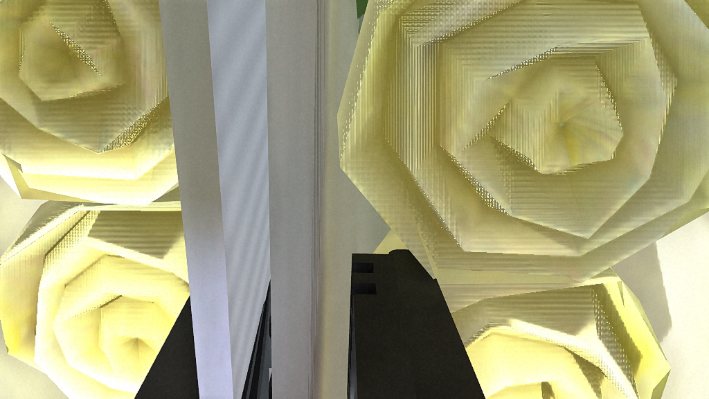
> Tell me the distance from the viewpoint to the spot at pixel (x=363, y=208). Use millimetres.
248 millimetres
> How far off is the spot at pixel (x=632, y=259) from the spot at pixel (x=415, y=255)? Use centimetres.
3.9 centimetres
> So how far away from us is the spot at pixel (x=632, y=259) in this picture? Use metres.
0.088 metres
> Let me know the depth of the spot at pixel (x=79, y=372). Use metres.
0.087 metres
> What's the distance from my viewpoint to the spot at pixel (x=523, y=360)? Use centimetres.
7.0 centimetres
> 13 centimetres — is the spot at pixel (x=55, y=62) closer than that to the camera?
Yep
